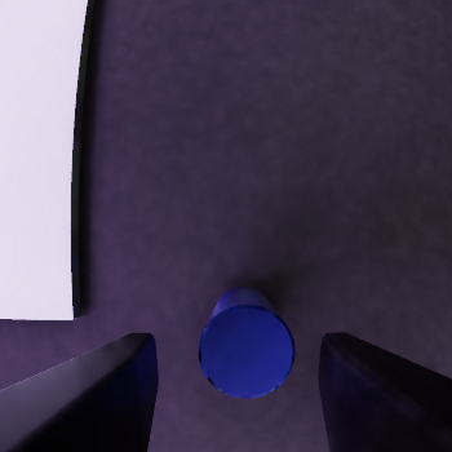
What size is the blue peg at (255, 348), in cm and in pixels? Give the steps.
Actual size ≈ 1.6 cm
Edge pixels: (206, 324), (291, 366)
Size in the image = √((291 - 206)² + (366 - 324)²) = 95 px
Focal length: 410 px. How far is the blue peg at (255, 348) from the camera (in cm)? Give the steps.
Distance = focal length × actual size / size in the image = 410 × 1.6 / 95 = 6.9 cm
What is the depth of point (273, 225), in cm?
11.5
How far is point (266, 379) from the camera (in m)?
0.066
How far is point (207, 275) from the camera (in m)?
0.115
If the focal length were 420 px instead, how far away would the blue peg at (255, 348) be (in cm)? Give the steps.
Distance = focal length × actual size / size in the image = 420 × 1.6 / 95 = 7.1 cm
